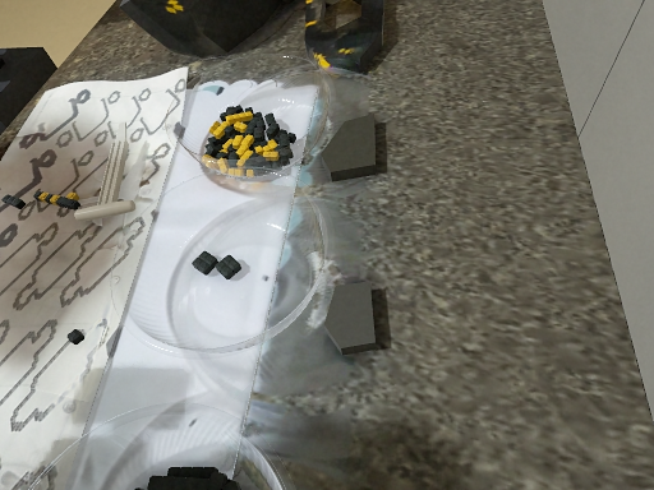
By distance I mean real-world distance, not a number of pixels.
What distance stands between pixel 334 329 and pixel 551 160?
257mm

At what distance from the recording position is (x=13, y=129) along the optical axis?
0.511m

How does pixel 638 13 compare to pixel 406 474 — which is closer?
pixel 406 474

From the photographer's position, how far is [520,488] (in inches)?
9.61

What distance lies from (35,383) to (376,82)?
17.00 inches

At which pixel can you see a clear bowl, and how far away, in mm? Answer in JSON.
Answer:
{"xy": [173, 306], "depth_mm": 336}

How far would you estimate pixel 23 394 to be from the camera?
0.309 meters

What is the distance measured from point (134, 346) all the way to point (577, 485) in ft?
1.016

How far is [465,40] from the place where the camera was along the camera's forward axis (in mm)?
508

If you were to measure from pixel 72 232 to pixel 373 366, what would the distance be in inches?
12.07

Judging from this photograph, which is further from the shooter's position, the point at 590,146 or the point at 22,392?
the point at 590,146

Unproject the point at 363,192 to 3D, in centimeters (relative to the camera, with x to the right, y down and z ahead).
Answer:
(3.4, -4.9, 38.8)

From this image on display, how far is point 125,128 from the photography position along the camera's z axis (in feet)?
1.550

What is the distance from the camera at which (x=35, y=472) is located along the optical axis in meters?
0.277

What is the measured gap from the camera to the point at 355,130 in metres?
0.417

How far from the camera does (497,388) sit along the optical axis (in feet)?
0.908

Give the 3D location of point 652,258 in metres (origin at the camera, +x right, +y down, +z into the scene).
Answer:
(0.206, 0.008, 0.266)

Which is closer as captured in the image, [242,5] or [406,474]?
[406,474]
